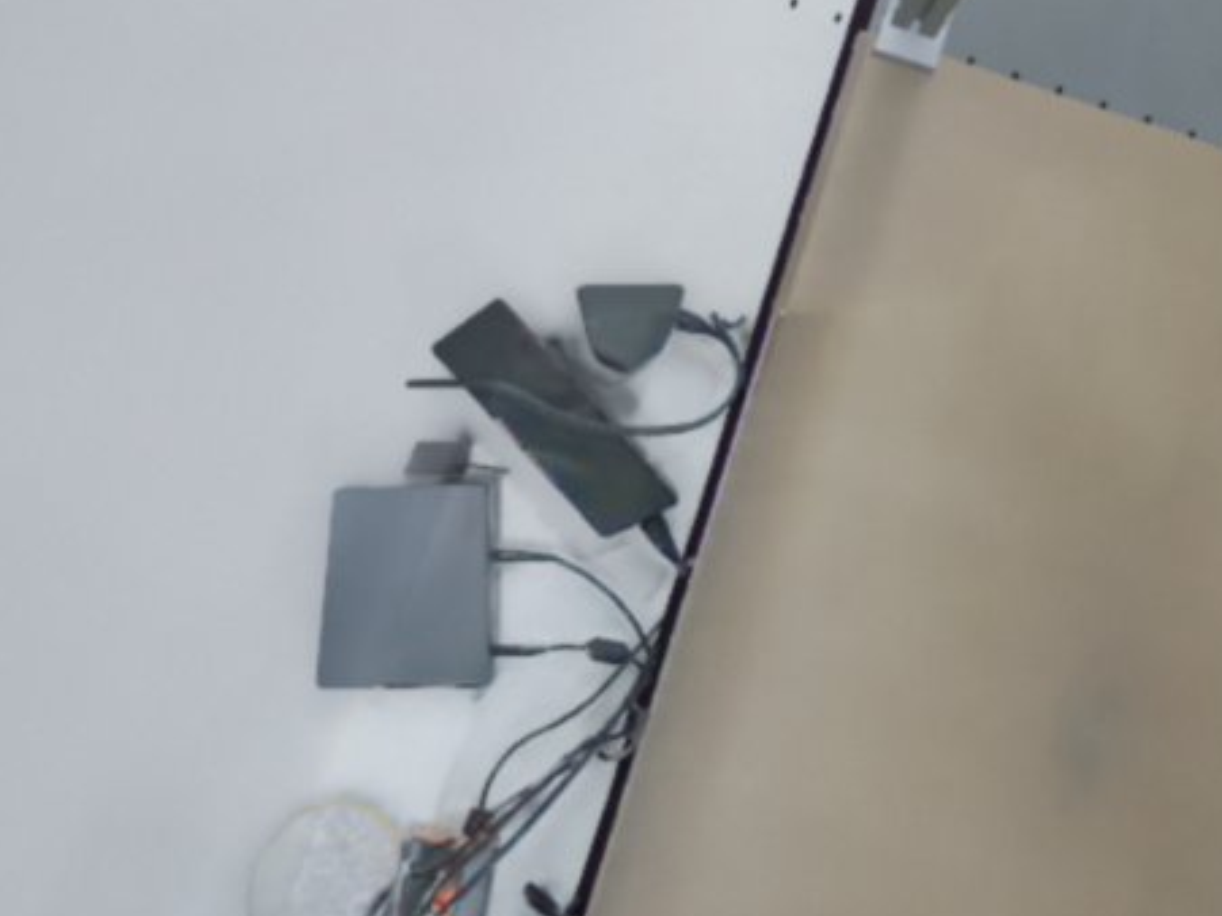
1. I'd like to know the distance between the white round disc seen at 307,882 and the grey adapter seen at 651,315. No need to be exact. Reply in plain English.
The distance is about 48 centimeters.
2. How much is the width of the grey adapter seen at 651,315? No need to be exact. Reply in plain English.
Something like 7 centimeters.
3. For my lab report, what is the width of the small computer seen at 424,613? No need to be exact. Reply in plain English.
12 centimeters, roughly.
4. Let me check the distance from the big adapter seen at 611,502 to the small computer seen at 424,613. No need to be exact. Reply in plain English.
About 16 centimeters, straight-line.
